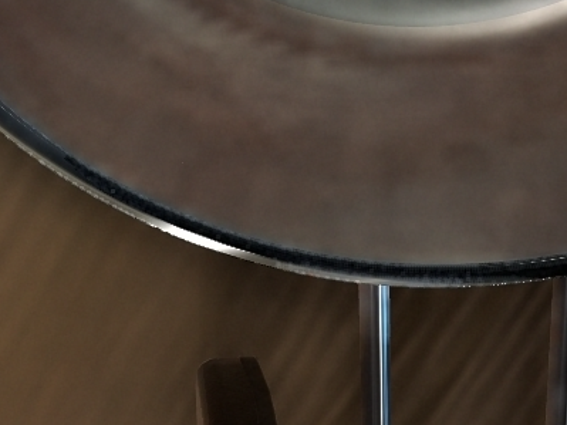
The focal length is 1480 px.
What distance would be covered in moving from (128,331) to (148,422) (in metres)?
0.012

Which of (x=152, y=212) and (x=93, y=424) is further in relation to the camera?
(x=93, y=424)

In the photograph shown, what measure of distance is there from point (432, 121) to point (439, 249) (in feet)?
0.052

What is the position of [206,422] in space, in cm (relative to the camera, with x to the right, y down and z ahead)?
(-0.8, 2.2, 15.1)

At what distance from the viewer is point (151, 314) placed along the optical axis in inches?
6.99

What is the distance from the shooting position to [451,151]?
160 millimetres

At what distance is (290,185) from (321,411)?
0.040 metres

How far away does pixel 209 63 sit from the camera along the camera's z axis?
15.9cm

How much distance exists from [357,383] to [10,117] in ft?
0.200

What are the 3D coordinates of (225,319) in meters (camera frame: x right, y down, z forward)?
(-0.007, 0.013, 0.178)

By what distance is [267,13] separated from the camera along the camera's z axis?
164 mm

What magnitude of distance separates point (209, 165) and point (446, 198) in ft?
0.083

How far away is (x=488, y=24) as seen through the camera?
0.550ft

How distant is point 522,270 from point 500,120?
0.018 m

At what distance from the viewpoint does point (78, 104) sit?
148 millimetres

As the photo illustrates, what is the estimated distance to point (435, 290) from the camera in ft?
0.590

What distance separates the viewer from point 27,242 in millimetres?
173

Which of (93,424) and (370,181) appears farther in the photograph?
(93,424)

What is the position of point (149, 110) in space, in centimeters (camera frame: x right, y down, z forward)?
(-1.4, -1.1, 15.3)

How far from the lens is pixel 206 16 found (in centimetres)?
16.1
